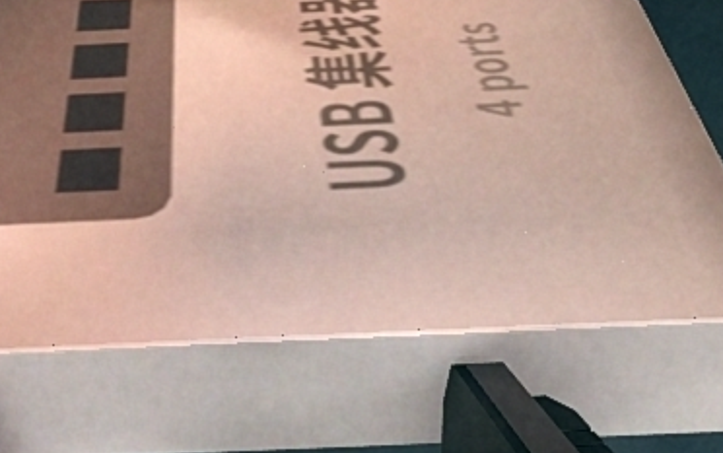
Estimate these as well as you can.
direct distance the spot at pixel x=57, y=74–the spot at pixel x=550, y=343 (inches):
4
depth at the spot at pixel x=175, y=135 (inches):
7
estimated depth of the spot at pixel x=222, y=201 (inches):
6
